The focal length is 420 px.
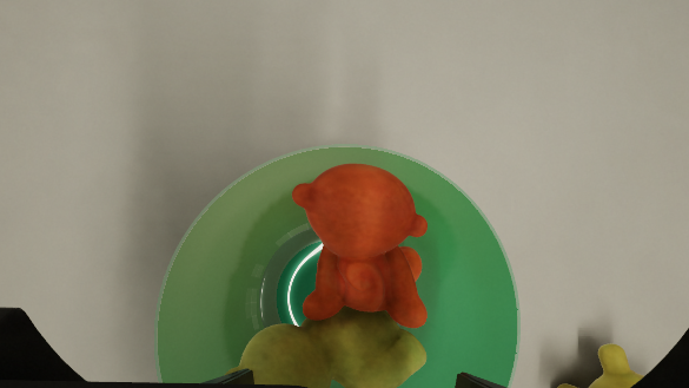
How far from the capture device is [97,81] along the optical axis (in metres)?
0.253

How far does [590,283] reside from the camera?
0.271 m

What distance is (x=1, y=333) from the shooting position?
1.96 inches

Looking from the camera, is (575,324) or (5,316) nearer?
(5,316)

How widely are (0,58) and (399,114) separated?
23.6cm

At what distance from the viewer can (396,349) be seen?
21.5 centimetres

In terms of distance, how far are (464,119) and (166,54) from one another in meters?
0.190

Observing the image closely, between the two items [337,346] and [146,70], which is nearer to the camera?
[337,346]

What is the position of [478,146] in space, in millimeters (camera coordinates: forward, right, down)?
(272, 88, -31)

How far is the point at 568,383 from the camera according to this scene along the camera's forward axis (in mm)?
263

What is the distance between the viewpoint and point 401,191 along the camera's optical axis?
7.30 inches

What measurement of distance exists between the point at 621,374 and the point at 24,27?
0.400 m

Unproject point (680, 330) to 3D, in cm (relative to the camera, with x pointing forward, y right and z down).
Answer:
(27.4, 22.5, 9.2)

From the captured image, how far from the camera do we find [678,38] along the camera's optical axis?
11.52 inches

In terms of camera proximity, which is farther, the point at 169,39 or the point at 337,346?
the point at 169,39

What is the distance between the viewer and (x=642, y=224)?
10.94 inches

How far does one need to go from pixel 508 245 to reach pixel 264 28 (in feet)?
0.679
